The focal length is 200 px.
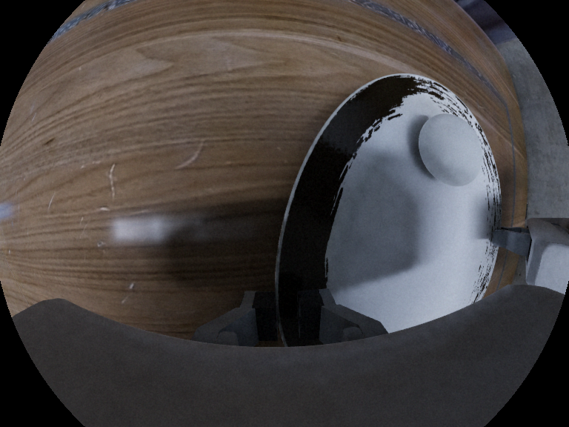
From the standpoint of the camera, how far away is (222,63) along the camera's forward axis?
0.10 meters

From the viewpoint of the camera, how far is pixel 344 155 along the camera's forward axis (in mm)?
92

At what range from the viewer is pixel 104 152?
87mm

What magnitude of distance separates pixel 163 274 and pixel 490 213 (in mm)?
305

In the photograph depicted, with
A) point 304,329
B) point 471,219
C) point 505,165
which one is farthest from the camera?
point 505,165

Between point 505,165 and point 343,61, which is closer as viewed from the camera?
point 343,61

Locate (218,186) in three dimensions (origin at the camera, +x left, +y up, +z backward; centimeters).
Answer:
(3.7, 1.5, -10.7)

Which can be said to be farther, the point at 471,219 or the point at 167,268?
the point at 471,219

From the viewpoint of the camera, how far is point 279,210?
11.6cm

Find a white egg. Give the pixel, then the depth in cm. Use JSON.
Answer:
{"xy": [441, 133], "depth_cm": 7.8}

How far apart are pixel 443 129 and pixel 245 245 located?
0.13 metres

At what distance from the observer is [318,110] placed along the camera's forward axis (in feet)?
0.37

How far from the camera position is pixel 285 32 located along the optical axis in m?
0.10

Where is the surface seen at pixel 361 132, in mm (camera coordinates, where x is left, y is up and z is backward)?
(-40, 42, -94)

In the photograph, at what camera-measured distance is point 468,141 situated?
7.0 cm

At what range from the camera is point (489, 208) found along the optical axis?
13.7 centimetres

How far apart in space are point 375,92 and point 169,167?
0.12 meters

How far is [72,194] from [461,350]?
200mm
